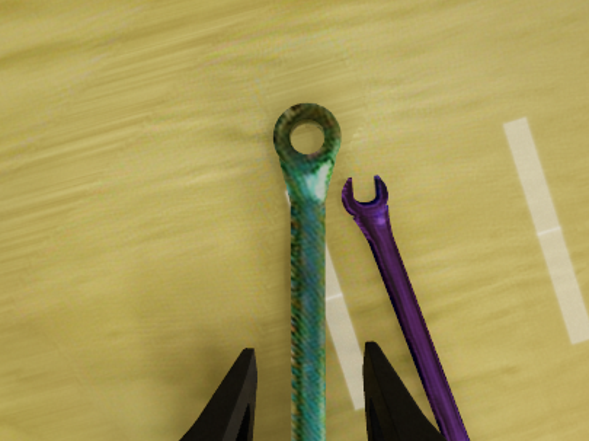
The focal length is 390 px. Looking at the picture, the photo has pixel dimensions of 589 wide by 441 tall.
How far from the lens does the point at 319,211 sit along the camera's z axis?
0.473ft

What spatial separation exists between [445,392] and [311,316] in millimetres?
58

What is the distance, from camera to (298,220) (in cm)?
14.4

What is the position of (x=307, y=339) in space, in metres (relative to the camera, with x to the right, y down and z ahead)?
(0.005, 0.044, 0.145)

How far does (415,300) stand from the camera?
0.144 m

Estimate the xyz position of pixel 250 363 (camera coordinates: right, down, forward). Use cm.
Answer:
(-1.2, 4.0, 11.0)

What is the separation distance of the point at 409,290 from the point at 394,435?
72 mm

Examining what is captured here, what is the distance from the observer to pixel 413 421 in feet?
0.260

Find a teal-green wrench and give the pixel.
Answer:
(306, 402)

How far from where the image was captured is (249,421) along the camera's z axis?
108mm

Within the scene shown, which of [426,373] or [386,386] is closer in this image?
[386,386]

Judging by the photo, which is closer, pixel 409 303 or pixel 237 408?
pixel 237 408

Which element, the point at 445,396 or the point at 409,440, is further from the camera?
the point at 445,396

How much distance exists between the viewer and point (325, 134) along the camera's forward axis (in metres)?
0.142

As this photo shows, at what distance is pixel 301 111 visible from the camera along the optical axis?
0.142 metres

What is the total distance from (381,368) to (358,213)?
6.2 cm

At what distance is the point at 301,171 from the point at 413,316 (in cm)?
6.8

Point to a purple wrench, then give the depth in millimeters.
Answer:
(421, 352), 143 millimeters

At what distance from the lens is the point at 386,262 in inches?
5.69
